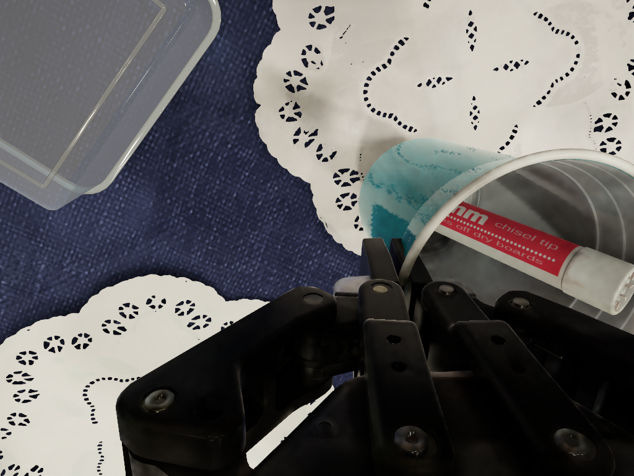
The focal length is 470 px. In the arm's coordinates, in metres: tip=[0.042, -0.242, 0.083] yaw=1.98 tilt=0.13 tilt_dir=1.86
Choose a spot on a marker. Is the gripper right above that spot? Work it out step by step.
Marker: pixel (522, 251)
Spot straight below the gripper: (328, 173)
Gap right in the image ~ 0.053 m
Gap up in the image ~ 0.004 m
Image right, in the arm's axes = (cos(yaw), sin(yaw)) = (cos(1.98), sin(1.98)) = (-0.398, 0.917)
Image up, in the arm's axes = (-sin(yaw), cos(yaw)) = (-0.917, -0.398)
Move = gap right * image right + gap up * image up = 0.053 * (-0.398, 0.917) + 0.004 * (-0.917, -0.398) = (-0.025, 0.047) m
New position = tip + move = (0.042, -0.242) + (-0.025, 0.047) = (0.017, -0.195) m
Length of the move = sqrt((-0.025)**2 + 0.047**2) = 0.053 m
Lined up (within 0.02 m)? 0.053 >= 0.02, so no
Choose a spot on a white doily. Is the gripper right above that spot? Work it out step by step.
White doily: pixel (53, 440)
Spot straight below the gripper: (328, 173)
Gap right in the image ~ -0.188 m
Gap up in the image ~ -0.190 m
Image right, in the arm's axes = (cos(yaw), sin(yaw)) = (cos(1.98), sin(1.98)) = (-0.398, 0.917)
Image up, in the arm's axes = (-sin(yaw), cos(yaw)) = (-0.917, -0.398)
Move = gap right * image right + gap up * image up = -0.188 * (-0.398, 0.917) + (-0.190) * (-0.917, -0.398) = (0.249, -0.097) m
New position = tip + move = (0.042, -0.242) + (0.249, -0.097) = (0.291, -0.339) m
Length of the move = sqrt(0.249**2 + (-0.097)**2) = 0.267 m
Lined up (within 0.02 m)? 0.267 >= 0.02, so no
